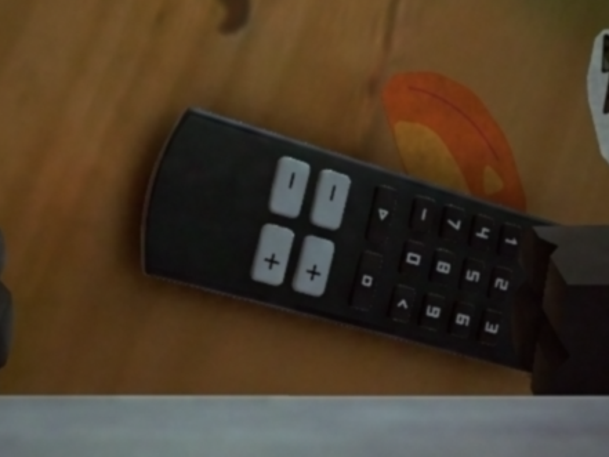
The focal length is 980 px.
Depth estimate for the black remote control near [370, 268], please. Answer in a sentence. The distance from the camera to the black remote control near [370, 268] comes out to 22 cm.
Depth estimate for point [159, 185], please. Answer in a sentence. The distance from the camera to point [159, 185] comes out to 20 cm.
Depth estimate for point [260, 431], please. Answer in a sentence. The distance from the camera to point [260, 431] comes out to 6 cm.
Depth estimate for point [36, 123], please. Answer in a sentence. The distance from the camera to point [36, 123] comes out to 21 cm.
